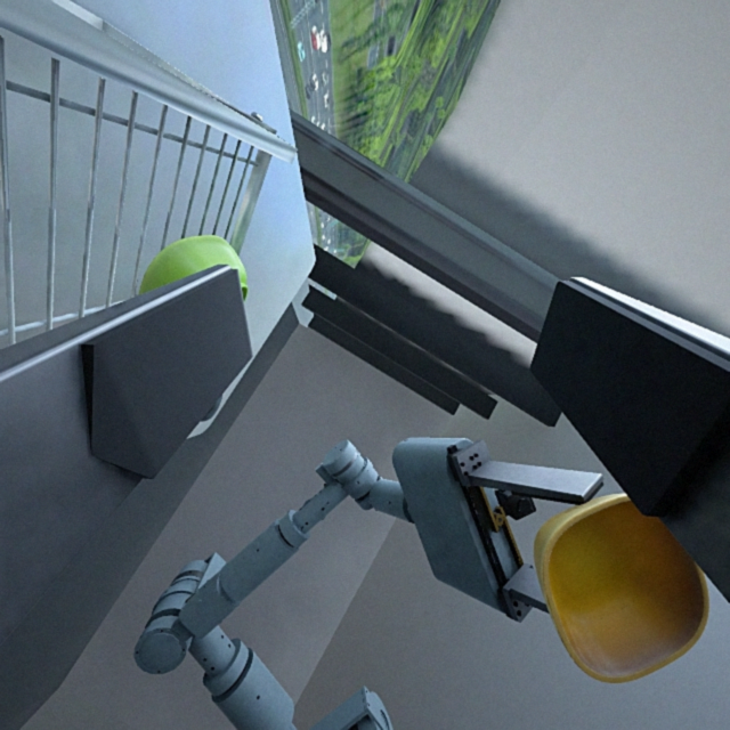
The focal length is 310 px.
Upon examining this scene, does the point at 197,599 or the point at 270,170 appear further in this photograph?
the point at 270,170

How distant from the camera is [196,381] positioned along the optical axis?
0.072 meters

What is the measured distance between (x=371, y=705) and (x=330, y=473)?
1.466 ft

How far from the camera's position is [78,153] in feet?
0.895

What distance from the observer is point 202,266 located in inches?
8.59

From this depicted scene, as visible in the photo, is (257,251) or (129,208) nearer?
(129,208)

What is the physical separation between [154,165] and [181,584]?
0.579 m

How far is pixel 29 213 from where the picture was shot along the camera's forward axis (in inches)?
10.43

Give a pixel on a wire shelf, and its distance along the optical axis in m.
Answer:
(32, 24), 0.086 m

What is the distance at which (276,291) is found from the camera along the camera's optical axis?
917 millimetres

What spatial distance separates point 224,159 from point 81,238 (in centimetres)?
21.6

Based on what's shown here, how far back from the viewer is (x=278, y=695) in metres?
0.515

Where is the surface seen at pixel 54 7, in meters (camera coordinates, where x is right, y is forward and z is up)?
(-0.086, 0.087, 0.099)

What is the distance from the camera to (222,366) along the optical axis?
0.273 feet

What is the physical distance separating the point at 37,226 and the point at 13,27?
275 millimetres

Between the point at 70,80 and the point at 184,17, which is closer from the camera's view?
the point at 70,80

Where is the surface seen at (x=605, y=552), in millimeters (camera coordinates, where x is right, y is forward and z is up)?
(160, 210, -125)

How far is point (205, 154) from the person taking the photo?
40.0 centimetres
